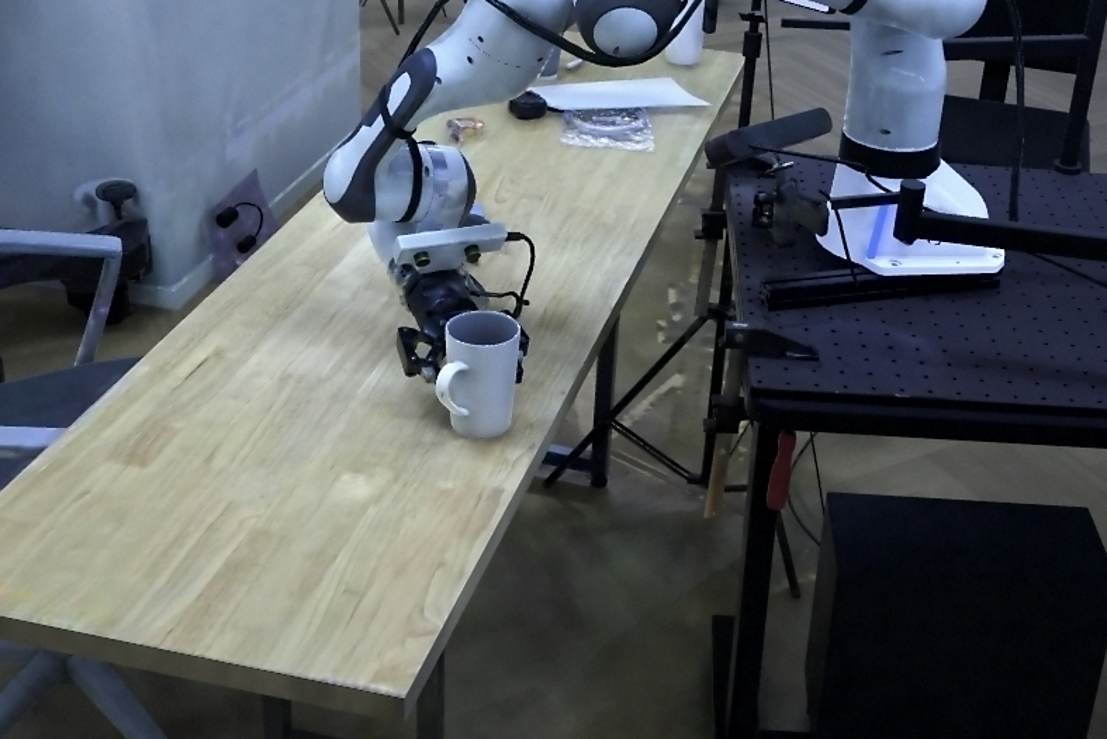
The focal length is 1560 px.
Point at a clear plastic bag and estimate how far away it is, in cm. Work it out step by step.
Position in the image: (615, 130)
Edge pixels: (562, 129), (652, 129)
Size in the image = 652 - 562 = 90 px
Actual size ≈ 15.6 cm
Distance = focal length * actual size / size in the image = 1560 * 15.6 / 90 = 270.4 cm
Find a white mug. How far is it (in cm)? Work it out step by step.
Position in the image: (484, 346)
Edge pixels: (469, 437), (483, 311)
Size in the image = sqrt((483 - 469)^2 + (437 - 311)^2) = 127 px
Actual size ≈ 14.6 cm
Distance = focal length * actual size / size in the image = 1560 * 14.6 / 127 = 179.3 cm
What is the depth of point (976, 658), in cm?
213.4
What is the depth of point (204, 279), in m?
3.509
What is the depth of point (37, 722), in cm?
226.9
